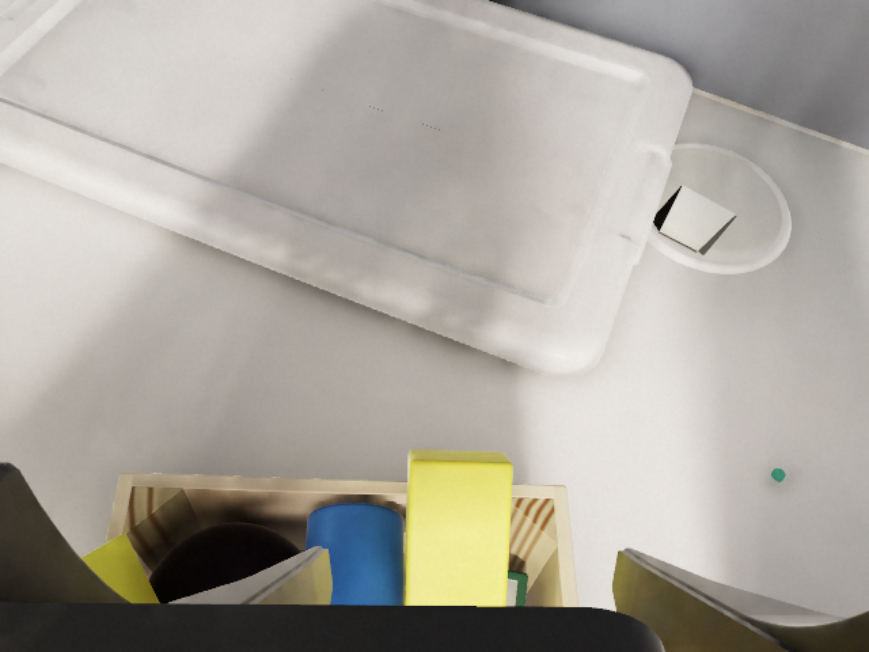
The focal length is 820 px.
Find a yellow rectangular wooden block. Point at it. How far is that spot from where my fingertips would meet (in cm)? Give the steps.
Where the fingertips would meet: pixel (472, 565), depth ≈ 16.1 cm
Yellow rectangular wooden block: pixel (443, 493), depth ≈ 22.6 cm
Forward = object depth - fingertip depth = 22.6 - 16.1 = 6.5 cm
Right of the fingertips ≈ -0.5 cm
Down from the fingertips ≈ -0.1 cm
Straight-line distance = √(forward² + right² + down²) = √(6.5² + (-0.5)² + (-0.1)²) = 6.5 cm
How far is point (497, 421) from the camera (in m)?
0.324
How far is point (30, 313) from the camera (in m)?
0.333
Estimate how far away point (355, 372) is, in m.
0.330
